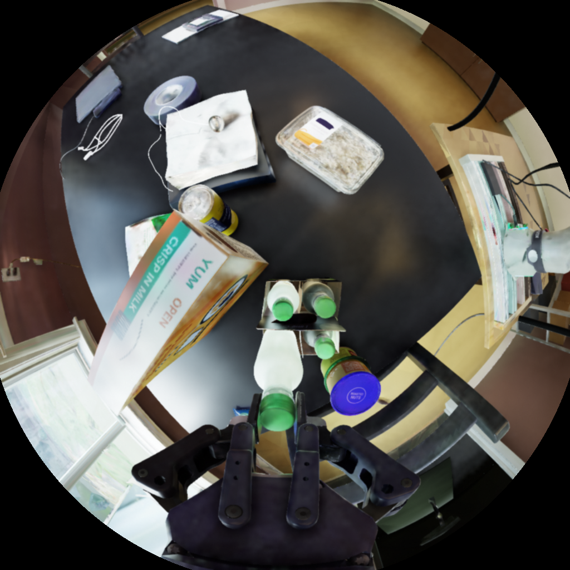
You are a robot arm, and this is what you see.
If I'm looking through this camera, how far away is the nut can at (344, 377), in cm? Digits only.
29.6
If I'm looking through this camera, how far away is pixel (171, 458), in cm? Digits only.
6.5
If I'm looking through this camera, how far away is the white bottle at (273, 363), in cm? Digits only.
17.4
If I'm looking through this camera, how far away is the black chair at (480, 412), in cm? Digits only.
19.0
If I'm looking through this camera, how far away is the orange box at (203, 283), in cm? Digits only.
11.1
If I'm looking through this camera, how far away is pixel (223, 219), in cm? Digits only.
30.2
